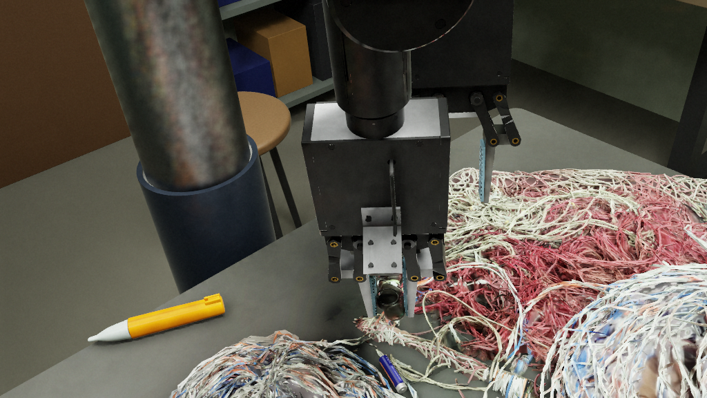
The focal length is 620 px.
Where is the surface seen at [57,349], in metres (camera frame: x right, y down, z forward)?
(-0.796, 0.404, 1.661)

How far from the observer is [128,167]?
7.677 feet

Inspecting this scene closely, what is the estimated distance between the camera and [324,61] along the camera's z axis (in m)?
2.489

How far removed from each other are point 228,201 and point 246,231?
6.0 cm

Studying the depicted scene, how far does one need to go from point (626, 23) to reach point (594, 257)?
6.214 ft

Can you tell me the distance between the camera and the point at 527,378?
1.950 ft

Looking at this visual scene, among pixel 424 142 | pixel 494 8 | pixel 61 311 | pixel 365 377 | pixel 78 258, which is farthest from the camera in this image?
pixel 78 258

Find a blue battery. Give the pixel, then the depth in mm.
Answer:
(383, 361), 635 mm

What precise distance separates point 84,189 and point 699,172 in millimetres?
2110

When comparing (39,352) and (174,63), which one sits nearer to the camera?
(174,63)

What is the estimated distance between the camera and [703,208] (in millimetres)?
754

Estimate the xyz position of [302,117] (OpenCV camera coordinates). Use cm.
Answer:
(-20.8, -33.6, 253.6)

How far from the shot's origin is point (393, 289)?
1.810 ft

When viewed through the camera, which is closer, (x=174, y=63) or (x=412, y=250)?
(x=412, y=250)

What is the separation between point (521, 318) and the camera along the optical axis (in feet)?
2.056

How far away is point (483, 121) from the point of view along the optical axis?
0.572 m

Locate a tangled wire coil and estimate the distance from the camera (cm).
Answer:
(291, 370), 60.1 cm

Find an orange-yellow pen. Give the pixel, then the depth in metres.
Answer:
[179, 315], 0.695 metres

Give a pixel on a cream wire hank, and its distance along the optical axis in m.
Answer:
(514,195), 0.790 m

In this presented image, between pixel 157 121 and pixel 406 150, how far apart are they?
40.1 centimetres

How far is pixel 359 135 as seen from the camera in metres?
0.383
